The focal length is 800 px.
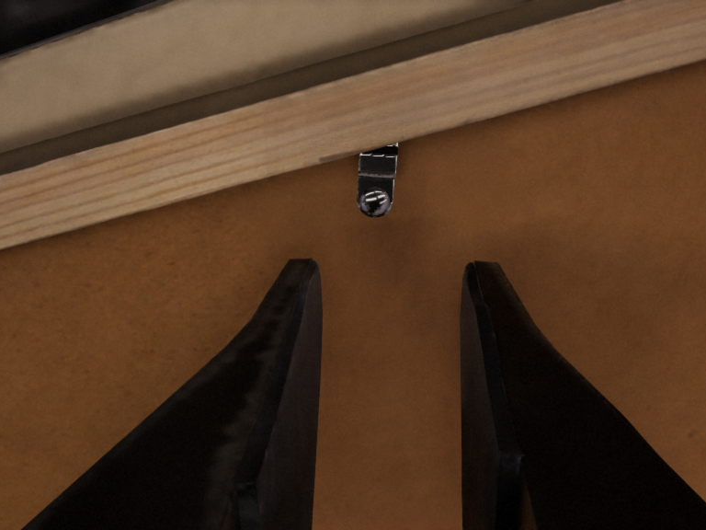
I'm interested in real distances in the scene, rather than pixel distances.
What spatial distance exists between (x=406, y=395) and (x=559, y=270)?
46 millimetres

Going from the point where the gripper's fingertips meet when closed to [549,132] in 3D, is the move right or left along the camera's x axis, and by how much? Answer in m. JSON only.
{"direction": "right", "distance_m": 0.032}

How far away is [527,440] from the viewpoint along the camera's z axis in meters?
0.092

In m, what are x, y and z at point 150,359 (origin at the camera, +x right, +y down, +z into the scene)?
(-0.046, 0.021, 0.184)

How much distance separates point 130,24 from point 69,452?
4.03 inches

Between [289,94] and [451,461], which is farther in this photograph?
[451,461]

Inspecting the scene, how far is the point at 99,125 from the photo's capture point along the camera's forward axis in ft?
0.559

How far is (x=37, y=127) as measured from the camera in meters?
0.174

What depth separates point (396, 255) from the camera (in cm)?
17.0

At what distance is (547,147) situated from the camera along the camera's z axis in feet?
0.519

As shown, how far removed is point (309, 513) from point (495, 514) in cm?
4.2

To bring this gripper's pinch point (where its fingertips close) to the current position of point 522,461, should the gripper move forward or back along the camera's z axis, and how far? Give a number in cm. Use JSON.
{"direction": "back", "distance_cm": 5.7}

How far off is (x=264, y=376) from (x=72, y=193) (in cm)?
7.3

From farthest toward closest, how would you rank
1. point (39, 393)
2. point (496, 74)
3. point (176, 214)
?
point (39, 393) → point (176, 214) → point (496, 74)

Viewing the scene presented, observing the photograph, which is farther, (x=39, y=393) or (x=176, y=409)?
(x=39, y=393)

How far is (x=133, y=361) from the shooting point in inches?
7.27

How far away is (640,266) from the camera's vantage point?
16.9 centimetres

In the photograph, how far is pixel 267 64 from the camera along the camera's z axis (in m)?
0.166

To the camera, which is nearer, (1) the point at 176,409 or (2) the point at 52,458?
(1) the point at 176,409

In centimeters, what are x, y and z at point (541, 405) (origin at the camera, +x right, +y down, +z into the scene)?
(2.3, 1.7, 9.8)

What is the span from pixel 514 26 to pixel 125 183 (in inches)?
3.09

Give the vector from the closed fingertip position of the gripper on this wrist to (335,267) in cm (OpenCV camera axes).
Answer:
(-1.1, -1.1, 2.6)

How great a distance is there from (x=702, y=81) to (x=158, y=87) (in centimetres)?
10.9

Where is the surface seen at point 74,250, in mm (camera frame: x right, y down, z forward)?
(-59, -3, 172)

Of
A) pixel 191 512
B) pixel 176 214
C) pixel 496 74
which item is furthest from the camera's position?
pixel 176 214

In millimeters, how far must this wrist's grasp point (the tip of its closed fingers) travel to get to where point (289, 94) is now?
46

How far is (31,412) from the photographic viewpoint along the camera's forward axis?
19.2 cm
